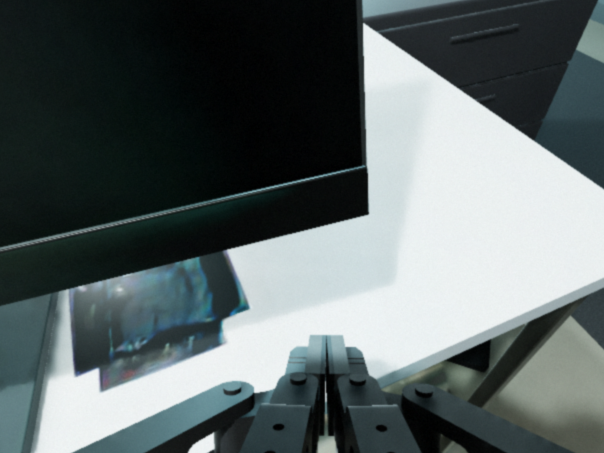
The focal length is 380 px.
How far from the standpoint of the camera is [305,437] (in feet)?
0.247

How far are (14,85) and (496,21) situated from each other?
1298 mm

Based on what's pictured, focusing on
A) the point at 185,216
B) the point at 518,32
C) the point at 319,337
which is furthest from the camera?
the point at 518,32

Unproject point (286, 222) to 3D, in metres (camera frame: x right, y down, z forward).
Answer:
(-0.007, 0.000, 0.185)

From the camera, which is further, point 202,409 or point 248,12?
point 248,12

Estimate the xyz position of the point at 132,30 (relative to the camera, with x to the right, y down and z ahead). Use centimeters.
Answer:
(-5.5, -6.3, 14.0)

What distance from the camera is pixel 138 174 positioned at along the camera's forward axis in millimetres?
162

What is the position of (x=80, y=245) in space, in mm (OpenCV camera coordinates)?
(-92, 10, 166)

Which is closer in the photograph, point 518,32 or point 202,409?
point 202,409

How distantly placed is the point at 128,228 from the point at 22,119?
0.164 feet

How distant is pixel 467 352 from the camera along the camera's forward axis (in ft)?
3.369

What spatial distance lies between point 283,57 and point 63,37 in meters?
0.072

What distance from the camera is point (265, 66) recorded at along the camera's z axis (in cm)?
15.5

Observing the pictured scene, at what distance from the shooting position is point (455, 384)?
0.990 metres

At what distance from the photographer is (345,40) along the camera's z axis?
157mm

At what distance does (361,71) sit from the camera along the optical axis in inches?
6.47

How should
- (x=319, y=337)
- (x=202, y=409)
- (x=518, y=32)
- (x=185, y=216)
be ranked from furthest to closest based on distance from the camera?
(x=518, y=32)
(x=185, y=216)
(x=319, y=337)
(x=202, y=409)

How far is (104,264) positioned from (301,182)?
9.4 cm

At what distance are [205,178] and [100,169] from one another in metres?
0.039

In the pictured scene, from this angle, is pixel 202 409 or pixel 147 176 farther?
pixel 147 176

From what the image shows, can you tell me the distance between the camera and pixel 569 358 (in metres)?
1.020

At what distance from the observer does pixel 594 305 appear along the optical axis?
1136 millimetres

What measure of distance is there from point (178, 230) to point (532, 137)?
1.688 m
